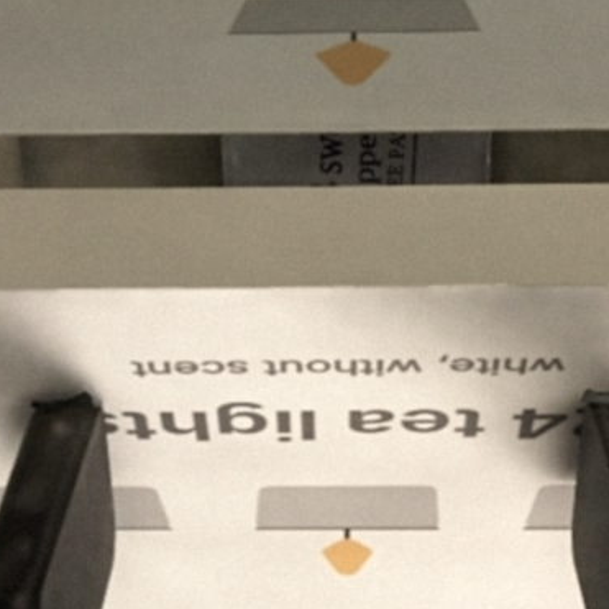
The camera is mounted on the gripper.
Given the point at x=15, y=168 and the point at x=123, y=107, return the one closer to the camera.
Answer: point at x=123, y=107
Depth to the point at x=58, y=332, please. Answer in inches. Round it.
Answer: 6
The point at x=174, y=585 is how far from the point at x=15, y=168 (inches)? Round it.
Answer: 4
